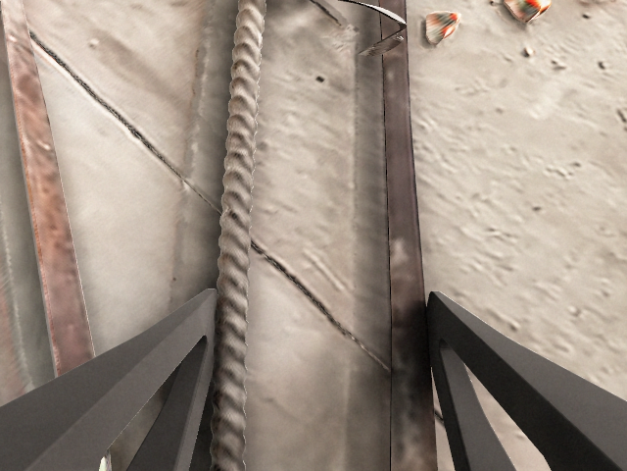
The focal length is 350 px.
**What's the distance to the file @ column 73, row 343 from the camera position?**
0.110 metres.

**i need the depth for the thin dark strip @ column 386, row 44**
0.123 metres.

**Give me the depth of the surface at column 599, row 150.**
0.129 metres.

**Tell me how far it is between the thin dark strip @ column 386, row 44 and the file @ column 73, row 343.**
0.143 metres.

**Measure how far the small orange scrap @ column 436, row 24 and the surface at column 577, row 146 are from each other.**
0.070 metres.

